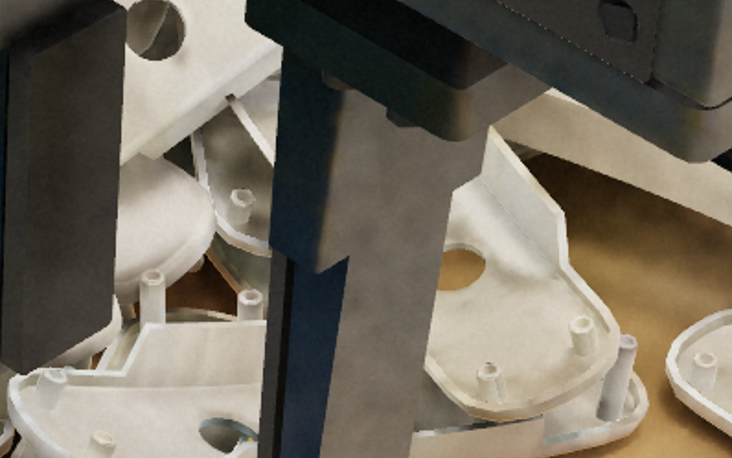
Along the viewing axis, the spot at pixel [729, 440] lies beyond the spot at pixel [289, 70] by 186 millimetres.
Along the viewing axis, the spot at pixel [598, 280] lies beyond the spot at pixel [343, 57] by 231 millimetres.
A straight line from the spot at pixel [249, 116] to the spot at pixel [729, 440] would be 80 millimetres long.
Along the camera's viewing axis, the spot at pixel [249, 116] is 645 millimetres out.
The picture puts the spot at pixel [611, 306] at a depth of 650 millimetres.
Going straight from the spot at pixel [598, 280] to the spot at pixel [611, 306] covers 6 millimetres.
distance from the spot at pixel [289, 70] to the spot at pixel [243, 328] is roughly 173 millimetres
